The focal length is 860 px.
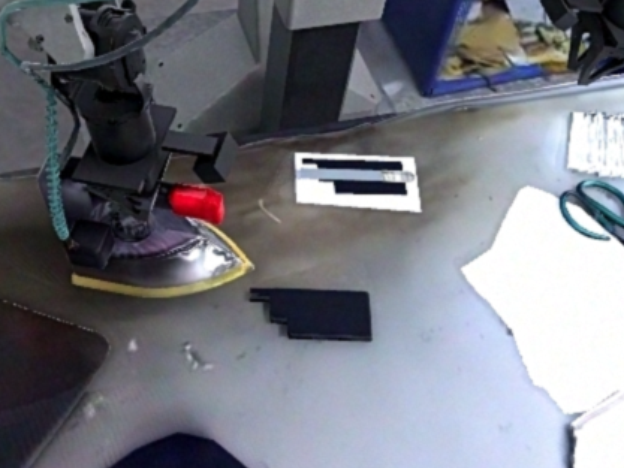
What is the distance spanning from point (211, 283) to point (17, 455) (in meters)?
0.256

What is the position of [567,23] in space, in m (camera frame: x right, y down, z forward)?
(0.293, -0.242, 0.979)

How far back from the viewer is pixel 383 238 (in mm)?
1065

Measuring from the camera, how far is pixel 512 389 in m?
0.969

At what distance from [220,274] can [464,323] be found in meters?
0.295

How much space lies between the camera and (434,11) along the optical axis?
2216mm

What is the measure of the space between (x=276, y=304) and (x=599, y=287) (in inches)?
15.65

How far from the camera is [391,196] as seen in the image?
43.39 inches

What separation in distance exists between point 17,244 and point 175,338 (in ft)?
0.732

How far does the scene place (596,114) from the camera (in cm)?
122.3

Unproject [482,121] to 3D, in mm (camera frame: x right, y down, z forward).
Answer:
(239, -158, 1203)

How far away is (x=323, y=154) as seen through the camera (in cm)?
112.9

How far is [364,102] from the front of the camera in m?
1.826

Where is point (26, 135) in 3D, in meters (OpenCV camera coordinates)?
(-0.715, -0.247, 2.113)

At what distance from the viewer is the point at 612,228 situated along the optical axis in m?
1.105

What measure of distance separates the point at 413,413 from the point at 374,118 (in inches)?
17.32

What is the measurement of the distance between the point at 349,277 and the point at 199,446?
27.1 centimetres

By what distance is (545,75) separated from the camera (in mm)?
2480
